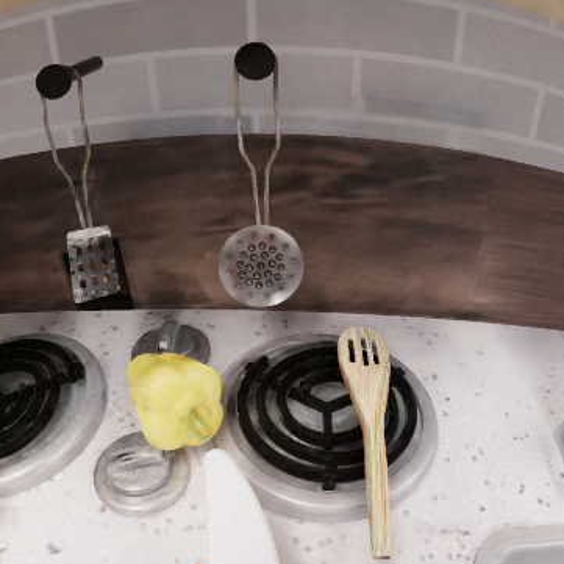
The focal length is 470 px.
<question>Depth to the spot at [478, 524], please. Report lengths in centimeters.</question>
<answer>About 21cm from the camera.</answer>
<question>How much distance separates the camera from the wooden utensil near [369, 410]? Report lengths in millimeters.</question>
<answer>Looks like 242mm.</answer>
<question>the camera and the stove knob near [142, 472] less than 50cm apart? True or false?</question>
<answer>true</answer>
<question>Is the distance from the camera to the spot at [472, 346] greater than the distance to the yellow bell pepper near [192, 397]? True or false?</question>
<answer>true</answer>
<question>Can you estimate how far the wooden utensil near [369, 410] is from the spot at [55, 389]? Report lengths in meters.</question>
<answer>Roughly 0.18m.</answer>
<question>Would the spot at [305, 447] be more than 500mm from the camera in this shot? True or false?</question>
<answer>false</answer>
